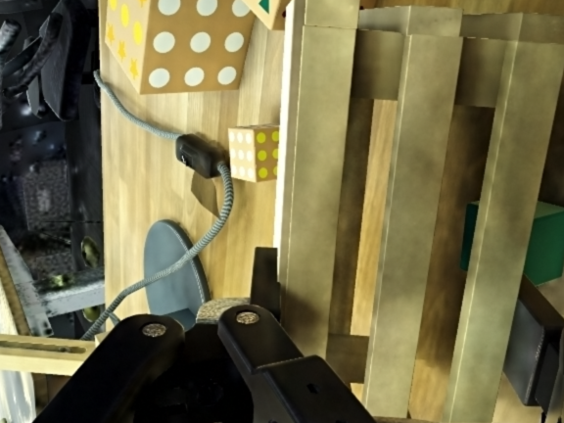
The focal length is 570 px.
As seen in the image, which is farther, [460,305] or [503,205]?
[460,305]

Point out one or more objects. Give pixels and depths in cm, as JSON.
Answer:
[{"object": "black inline switch", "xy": [206, 166], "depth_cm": 40.8}, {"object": "wooden crate", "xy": [399, 40], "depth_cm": 12.8}]

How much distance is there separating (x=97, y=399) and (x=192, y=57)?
284 millimetres

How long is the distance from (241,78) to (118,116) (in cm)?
27.1

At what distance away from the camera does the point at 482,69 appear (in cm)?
13.0

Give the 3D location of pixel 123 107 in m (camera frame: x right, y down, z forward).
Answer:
(-0.156, -0.103, 0.560)

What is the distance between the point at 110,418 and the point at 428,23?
9.7cm

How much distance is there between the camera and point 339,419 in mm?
84

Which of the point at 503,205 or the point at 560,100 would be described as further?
the point at 560,100

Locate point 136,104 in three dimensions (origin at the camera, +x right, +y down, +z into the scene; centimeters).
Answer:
(-14.1, -10.4, 55.4)

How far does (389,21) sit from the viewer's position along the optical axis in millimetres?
142

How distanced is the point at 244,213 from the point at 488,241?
27.6cm

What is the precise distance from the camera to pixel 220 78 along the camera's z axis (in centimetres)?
36.7

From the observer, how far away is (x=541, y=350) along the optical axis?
12.9 centimetres

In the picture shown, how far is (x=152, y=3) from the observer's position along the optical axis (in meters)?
0.311

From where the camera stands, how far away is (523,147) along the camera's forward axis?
130mm

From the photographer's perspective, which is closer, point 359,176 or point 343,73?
point 343,73

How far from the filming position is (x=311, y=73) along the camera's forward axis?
0.124 meters
